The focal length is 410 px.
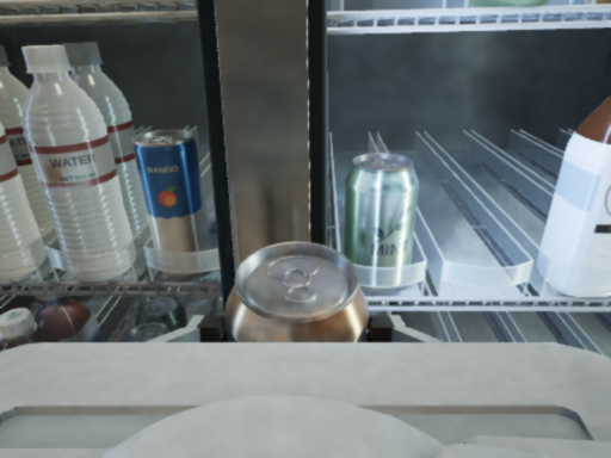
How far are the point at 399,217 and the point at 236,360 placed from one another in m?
0.26

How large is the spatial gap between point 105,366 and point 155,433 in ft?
0.24

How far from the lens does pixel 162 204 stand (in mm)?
359

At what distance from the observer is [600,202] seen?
1.097ft

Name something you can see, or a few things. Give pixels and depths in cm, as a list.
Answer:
- blue silver slim can (170, 231): 37.1 cm
- green can (370, 233): 36.4 cm
- clear water bottle (87, 218): 36.4 cm

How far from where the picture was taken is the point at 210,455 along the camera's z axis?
0.174 ft

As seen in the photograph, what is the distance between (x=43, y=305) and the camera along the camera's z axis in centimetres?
45.9

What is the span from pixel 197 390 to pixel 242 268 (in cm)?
7.9

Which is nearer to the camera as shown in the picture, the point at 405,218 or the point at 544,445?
the point at 544,445

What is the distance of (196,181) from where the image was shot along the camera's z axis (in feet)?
1.21

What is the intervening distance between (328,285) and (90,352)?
0.310 ft

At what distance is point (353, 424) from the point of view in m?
0.06

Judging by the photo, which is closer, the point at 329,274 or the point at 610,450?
the point at 610,450

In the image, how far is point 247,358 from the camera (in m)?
0.13

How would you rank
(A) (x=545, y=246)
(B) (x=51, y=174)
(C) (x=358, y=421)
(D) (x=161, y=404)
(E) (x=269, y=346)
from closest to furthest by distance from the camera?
(C) (x=358, y=421) < (D) (x=161, y=404) < (E) (x=269, y=346) < (B) (x=51, y=174) < (A) (x=545, y=246)

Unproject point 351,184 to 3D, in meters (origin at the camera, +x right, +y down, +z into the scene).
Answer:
(0.040, -0.039, 0.361)

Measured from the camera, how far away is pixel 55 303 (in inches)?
18.17

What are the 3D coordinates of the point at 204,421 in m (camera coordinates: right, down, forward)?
(-0.015, 0.028, 0.061)
